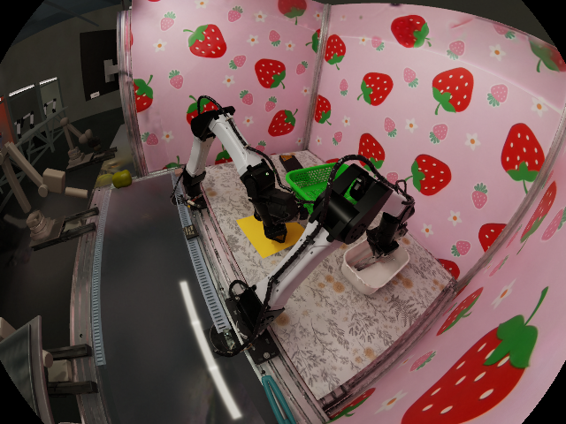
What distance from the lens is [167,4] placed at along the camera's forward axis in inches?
21.40

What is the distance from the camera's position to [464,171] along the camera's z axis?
0.603 metres

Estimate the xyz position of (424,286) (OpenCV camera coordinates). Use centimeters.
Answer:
(50.9, 26.8, 64.5)

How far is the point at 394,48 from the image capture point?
0.671 m

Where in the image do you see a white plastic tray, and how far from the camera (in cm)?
[378,276], 67.0 cm

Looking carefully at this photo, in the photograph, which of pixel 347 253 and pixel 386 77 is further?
pixel 386 77

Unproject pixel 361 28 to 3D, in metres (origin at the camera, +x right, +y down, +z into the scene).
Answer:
(0.380, -0.892, 0.760)

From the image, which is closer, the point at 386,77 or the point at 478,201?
the point at 478,201

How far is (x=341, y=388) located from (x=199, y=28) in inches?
55.04

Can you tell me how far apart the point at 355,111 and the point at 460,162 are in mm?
586

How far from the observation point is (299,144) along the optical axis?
1.404 m

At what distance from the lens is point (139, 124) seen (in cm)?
83.7

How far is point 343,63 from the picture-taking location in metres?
0.943

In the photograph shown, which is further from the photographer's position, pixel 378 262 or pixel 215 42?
pixel 215 42

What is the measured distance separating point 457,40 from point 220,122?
879 mm

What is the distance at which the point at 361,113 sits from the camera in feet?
3.186

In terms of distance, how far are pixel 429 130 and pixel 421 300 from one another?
0.637 metres

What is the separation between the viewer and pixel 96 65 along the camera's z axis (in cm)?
57.7
